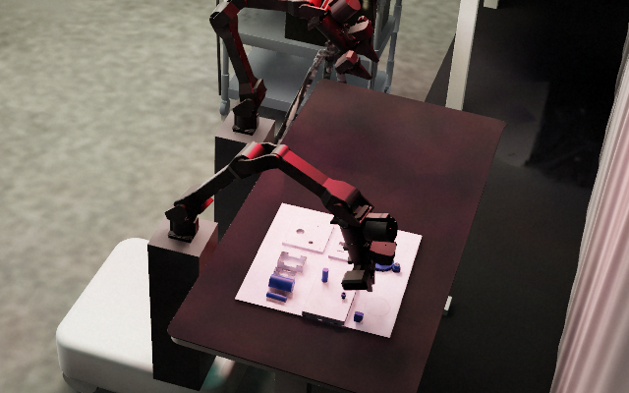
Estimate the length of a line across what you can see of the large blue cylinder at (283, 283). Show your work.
Physical size ≈ 6.1 cm
Edge pixels: (269, 280), (293, 286)
Apparent size = √((293 − 269)² + (286 − 280)²) = 25 px
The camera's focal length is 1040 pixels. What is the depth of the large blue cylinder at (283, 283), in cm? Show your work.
Depth = focal length × physical size / apparent size = 1040 × 6.1 / 25 = 253.8 cm
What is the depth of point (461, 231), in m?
2.771
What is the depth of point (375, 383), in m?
2.344
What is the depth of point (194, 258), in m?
2.639
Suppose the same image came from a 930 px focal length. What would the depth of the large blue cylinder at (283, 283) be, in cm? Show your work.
Depth = focal length × physical size / apparent size = 930 × 6.1 / 25 = 226.9 cm
